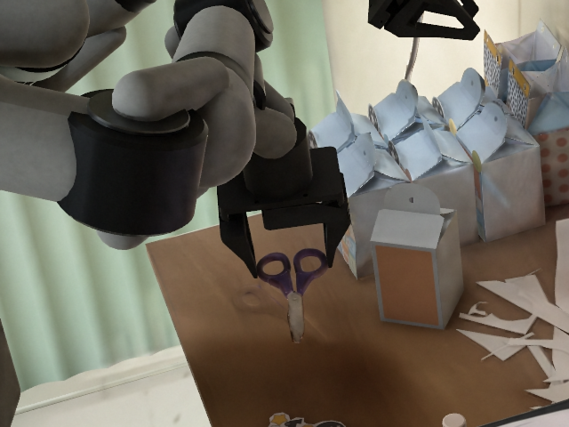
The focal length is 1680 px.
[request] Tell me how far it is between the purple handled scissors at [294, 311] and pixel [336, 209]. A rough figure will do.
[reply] 0.1 metres
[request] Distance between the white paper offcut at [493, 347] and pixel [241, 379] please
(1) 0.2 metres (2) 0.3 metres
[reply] 1
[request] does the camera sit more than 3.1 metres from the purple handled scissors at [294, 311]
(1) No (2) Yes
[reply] 1
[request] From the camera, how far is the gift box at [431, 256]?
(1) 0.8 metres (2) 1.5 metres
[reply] 2
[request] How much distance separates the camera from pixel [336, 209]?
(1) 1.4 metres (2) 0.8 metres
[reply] 1
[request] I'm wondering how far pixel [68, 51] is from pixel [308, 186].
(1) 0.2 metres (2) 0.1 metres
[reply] 1
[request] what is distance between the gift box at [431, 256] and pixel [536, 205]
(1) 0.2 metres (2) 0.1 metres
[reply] 1
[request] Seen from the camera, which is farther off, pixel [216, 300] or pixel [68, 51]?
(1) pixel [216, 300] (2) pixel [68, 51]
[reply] 1
